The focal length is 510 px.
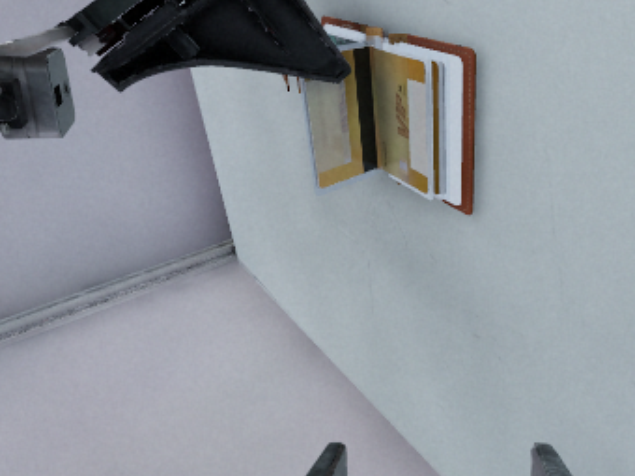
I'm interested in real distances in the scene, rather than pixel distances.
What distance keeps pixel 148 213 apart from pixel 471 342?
2.189 feet

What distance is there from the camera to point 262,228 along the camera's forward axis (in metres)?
0.746

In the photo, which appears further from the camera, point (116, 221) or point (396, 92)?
point (116, 221)

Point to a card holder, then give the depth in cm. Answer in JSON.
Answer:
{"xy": [454, 122], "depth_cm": 28.8}

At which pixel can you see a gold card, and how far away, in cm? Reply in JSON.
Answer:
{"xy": [396, 140], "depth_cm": 33.5}

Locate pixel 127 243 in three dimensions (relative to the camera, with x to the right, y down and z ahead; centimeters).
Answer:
(-27.8, 0.3, 91.5)

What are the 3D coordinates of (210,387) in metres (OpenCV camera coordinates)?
(-0.119, 0.184, 0.715)

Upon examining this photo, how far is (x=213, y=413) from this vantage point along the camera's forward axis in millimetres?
674

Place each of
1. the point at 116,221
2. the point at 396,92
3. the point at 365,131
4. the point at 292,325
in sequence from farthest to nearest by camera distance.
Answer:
the point at 116,221 > the point at 292,325 > the point at 365,131 > the point at 396,92

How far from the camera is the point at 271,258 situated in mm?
756

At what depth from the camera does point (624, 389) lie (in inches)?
9.70

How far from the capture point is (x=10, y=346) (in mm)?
882

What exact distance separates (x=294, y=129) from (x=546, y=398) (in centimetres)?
34.4

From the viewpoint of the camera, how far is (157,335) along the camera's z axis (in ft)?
2.745

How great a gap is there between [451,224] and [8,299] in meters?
0.745

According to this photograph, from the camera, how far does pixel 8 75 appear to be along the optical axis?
0.928 ft

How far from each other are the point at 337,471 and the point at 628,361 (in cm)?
17.6

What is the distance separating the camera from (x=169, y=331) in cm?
84.0

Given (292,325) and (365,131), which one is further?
(292,325)
